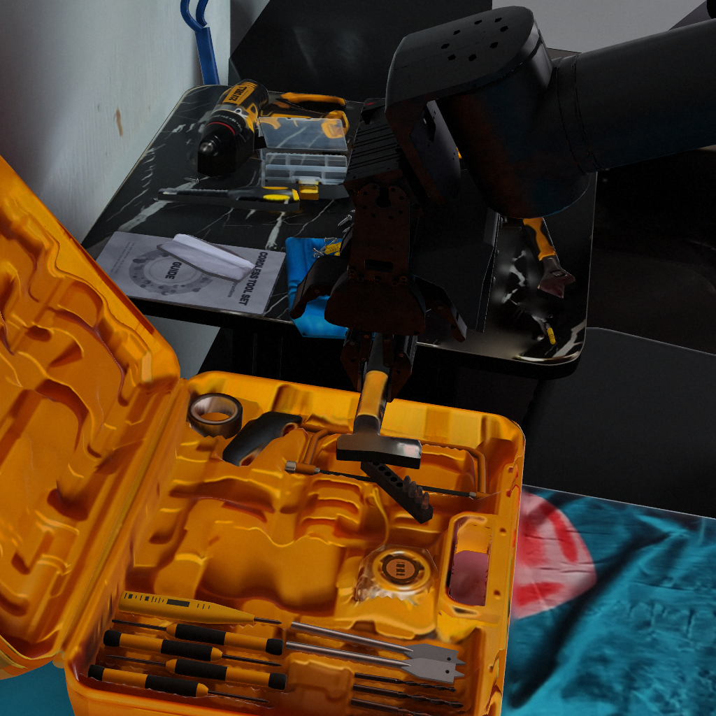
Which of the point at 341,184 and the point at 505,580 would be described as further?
the point at 341,184

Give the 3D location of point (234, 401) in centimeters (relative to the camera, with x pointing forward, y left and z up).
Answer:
(115.5, 10.4, -3.7)

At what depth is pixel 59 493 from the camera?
3.336 ft

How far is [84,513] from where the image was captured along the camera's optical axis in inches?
39.68

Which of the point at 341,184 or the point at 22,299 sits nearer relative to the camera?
the point at 22,299

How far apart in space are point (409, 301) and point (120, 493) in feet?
0.854

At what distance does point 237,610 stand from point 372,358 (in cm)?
24.4

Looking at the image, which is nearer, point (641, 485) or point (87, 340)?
point (87, 340)

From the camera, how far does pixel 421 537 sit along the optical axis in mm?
1059

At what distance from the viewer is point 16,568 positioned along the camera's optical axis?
3.118 ft

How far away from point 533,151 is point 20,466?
0.422 m

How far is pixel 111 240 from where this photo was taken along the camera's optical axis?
1410mm

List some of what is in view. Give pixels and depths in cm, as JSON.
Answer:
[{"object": "folded white paper", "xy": [217, 263], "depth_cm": 137.7}, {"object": "tape measure", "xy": [375, 572], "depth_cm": 100.0}, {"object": "hammer", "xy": [358, 444], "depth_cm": 102.6}, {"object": "instruction manual", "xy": [191, 285], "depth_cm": 135.1}, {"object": "small precision screwdriver", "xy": [264, 679], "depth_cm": 93.0}]

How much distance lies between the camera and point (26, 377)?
1031mm

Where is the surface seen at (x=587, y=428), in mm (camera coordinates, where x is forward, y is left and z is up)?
(1738, -291, -89)

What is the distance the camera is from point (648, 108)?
2.704 ft

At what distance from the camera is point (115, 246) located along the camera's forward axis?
1.401 metres
